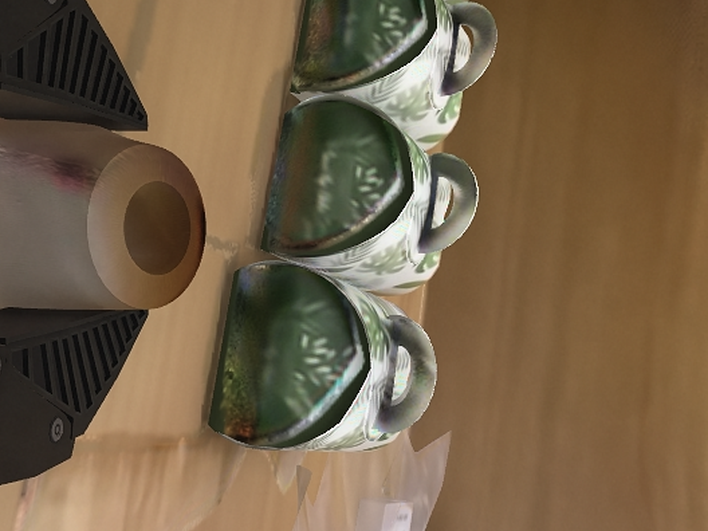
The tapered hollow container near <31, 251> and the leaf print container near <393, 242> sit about 0.157 meters from each other.
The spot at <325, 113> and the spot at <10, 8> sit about 0.180 meters from each other.
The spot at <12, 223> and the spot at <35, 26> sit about 0.045 meters from each other.
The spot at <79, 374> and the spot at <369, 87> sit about 0.180 meters from each other.
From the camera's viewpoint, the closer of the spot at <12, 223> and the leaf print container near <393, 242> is the spot at <12, 223>.
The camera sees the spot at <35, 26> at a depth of 0.149 meters.
